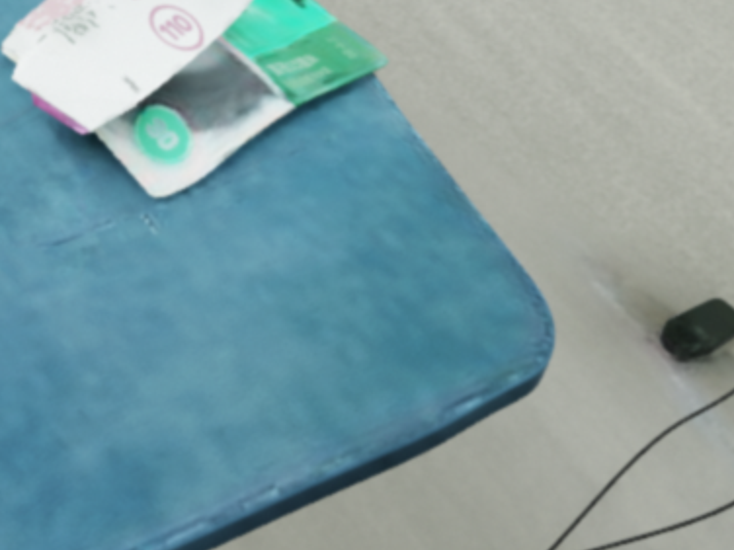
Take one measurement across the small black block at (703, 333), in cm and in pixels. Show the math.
True size: about 5.7 cm
Opposite edges: (690, 308), (712, 351)
Apparent size = sqrt((712 - 690)^2 + (351 - 308)^2) = 48 px
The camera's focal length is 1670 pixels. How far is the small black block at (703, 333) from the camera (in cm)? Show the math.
Distance = focal length * true size / apparent size = 1670 * 5.7 / 48 = 198.3 cm
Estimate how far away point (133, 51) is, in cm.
104.7
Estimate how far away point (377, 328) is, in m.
1.005
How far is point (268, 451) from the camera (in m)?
0.937
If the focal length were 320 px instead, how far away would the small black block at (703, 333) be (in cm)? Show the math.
Distance = focal length * true size / apparent size = 320 * 5.7 / 48 = 38.0 cm
